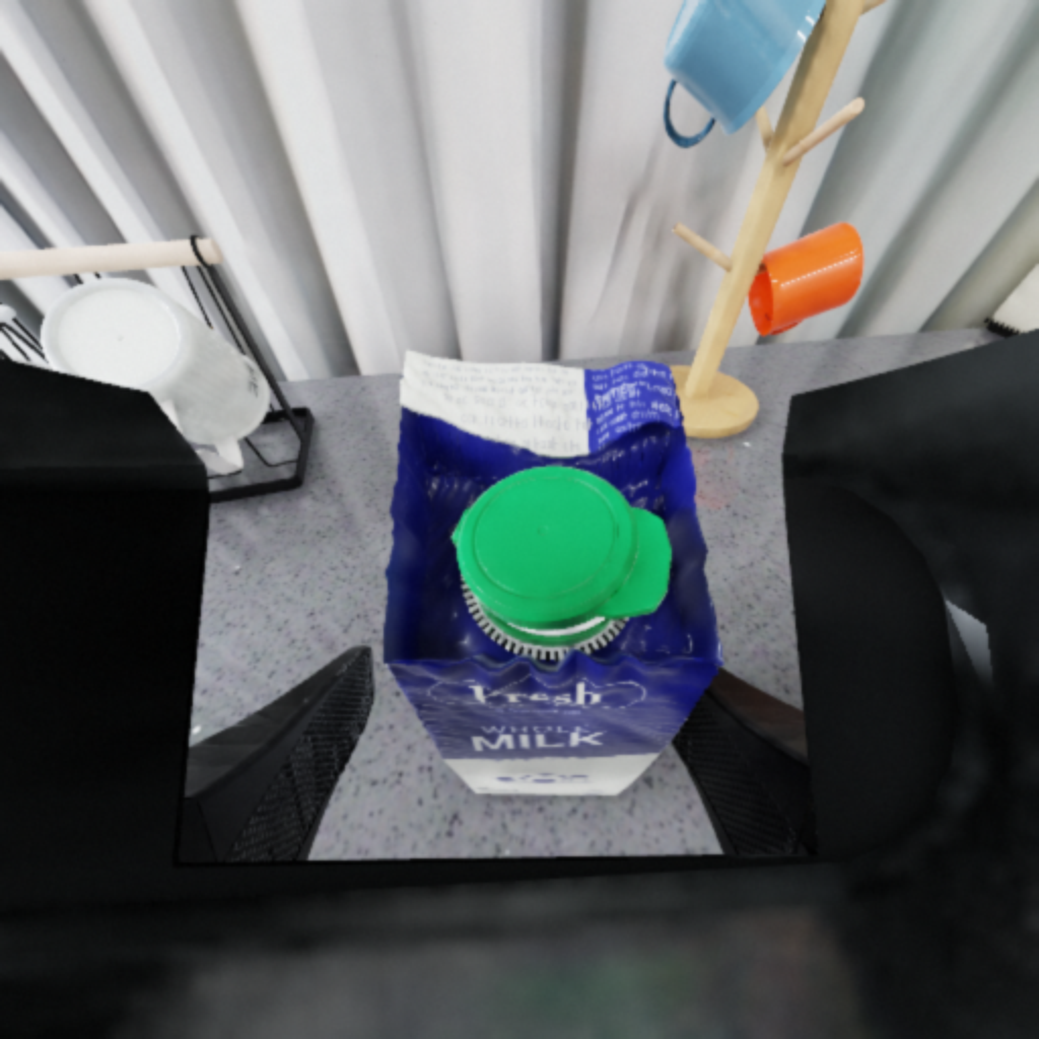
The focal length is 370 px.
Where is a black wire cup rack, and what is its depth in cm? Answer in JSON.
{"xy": [80, 260], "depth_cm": 24.4}
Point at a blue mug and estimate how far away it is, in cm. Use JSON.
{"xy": [729, 57], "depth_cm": 22.9}
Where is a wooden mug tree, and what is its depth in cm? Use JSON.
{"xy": [733, 404], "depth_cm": 40.8}
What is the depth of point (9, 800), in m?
0.020
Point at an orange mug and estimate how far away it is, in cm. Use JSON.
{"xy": [833, 260], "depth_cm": 30.8}
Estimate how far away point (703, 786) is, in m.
0.101
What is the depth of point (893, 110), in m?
0.379
